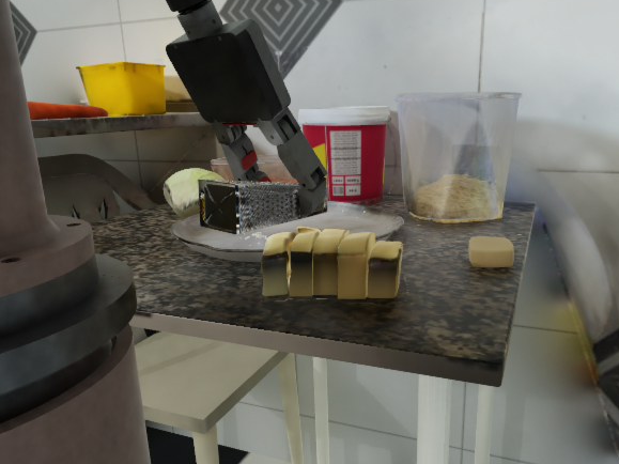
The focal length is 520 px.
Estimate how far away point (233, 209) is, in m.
0.676
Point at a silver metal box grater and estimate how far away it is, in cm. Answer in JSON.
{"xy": [236, 205], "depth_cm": 66.3}
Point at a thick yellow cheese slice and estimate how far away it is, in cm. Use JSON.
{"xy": [356, 261], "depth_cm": 51.6}
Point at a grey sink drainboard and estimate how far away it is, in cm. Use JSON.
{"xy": [103, 124], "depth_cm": 95.4}
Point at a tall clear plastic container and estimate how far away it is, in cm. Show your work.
Pixel: (448, 129)
Opposite edges: (458, 91), (458, 219)
Apparent size = 219 - 91 = 128 px
True size ≈ 19.5 cm
Distance from the camera = focal length × true size / apparent size = 520 × 19.5 / 128 = 79.2 cm
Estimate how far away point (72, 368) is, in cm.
21.1
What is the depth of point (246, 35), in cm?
59.4
